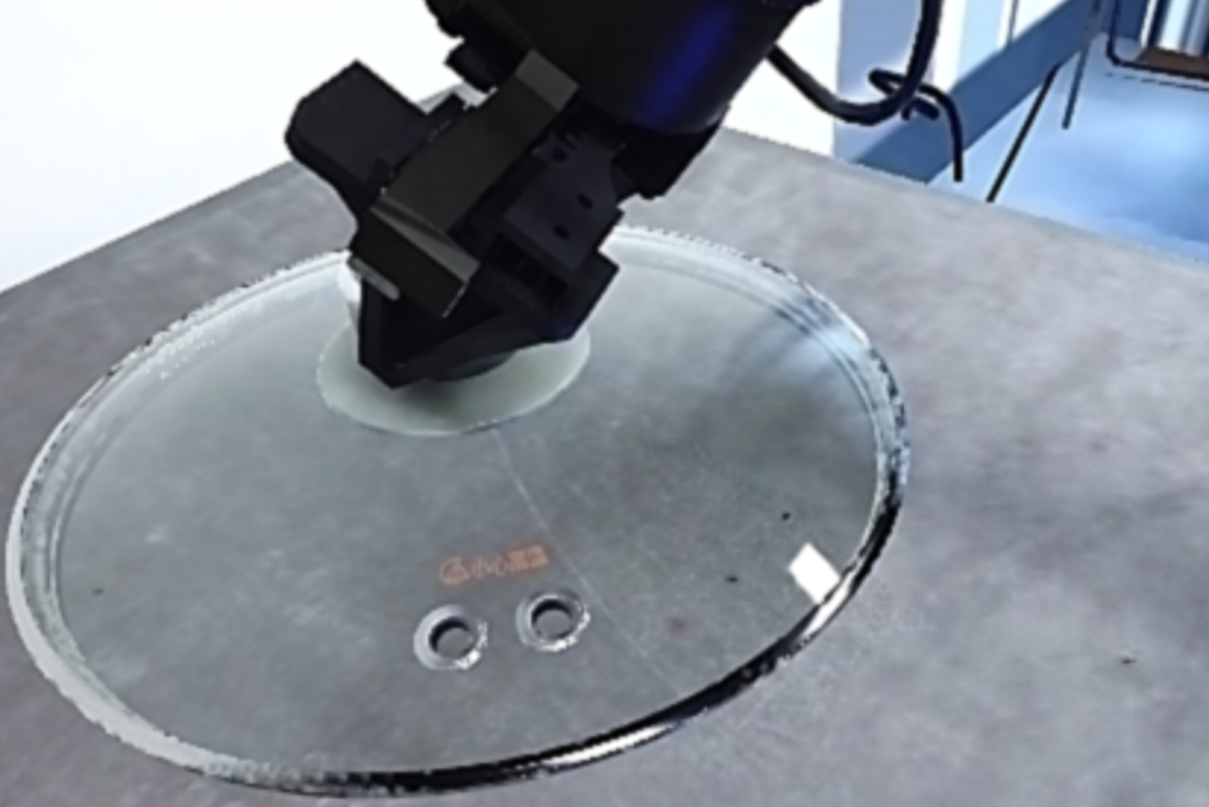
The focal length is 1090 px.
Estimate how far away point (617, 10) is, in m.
0.19
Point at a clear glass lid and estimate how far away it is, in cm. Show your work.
Pixel: (708, 470)
Endpoints: (6, 559), (906, 474)
Span in the image = √((906 - 6)² + (559 - 474)²) = 904 px
Physical span ≈ 22.2 cm
Depth = focal length × physical span / span in the image = 1090 × 22.2 / 904 = 26.8 cm
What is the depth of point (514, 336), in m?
0.22
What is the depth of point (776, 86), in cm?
136.8
